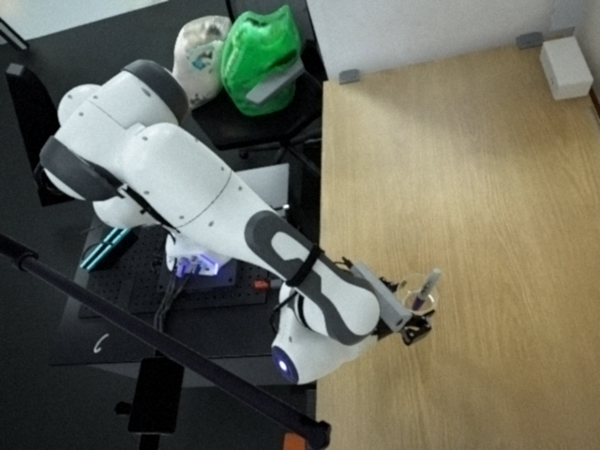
**Question:** I'm trying to figure out how much farther back pixel column 363, row 81 is than the marker seen at column 423, row 296. Any idea?
**Answer:** Around 52.3 cm, I think.

**Question:** distance camera pixel column 463, row 308
**Answer:** Looks like 91.4 cm.

**Question:** Could you estimate how far pixel column 208, row 153 is from the camera?
**Answer:** Around 52.3 cm.

**Question:** Tell me the distance from the camera to the white box seen at column 565, row 61.
**Answer:** About 109.6 cm from the camera.

